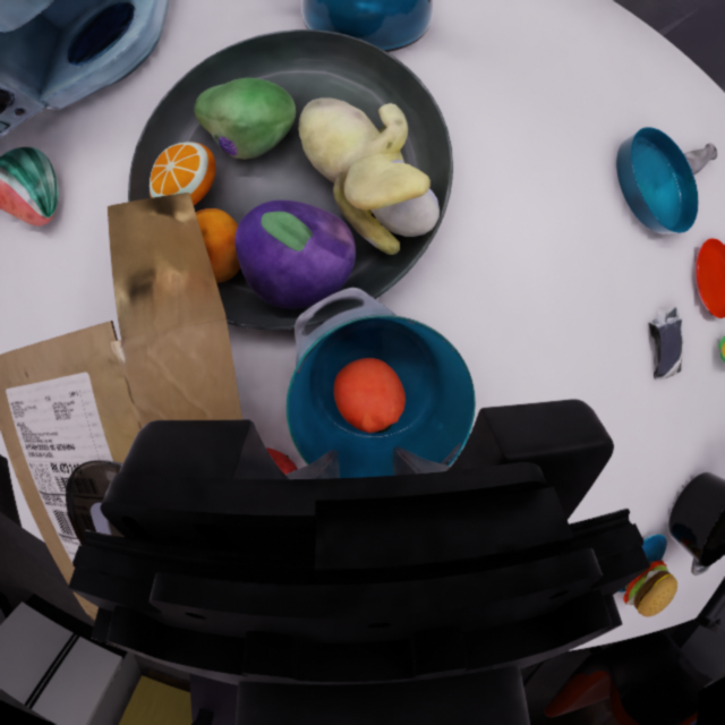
From the camera's point of view, which is nearer: the surface at [59, 429] or the teal frying pan near [671, 190]? Answer: surface at [59, 429]
Calculate the distance from the green toy food near [256, 126] to the purple toy food near [276, 246]. Give it in centimeters. Answer: 9.3
Estimate how far from the lens the purple toy food near [276, 246] is. Give it in centimeters. Answer: 20.1
Can you tell how far the green toy food near [256, 126] is from the camera (centimeters)? Answer: 20.2
Given the surface at [721, 436] and the surface at [252, 79], return the one farther from the camera. Answer: surface at [721, 436]
Give the depth of the surface at [641, 385] relative to the camera. Give it in centimeters. Answer: 30.3
Determine whether the surface at [137, 104] is located at a distance greater than 20 centimeters from the camera. Answer: yep
Estimate the camera's range to the surface at [103, 68]. Give it in centimeters. Answer: 19.2
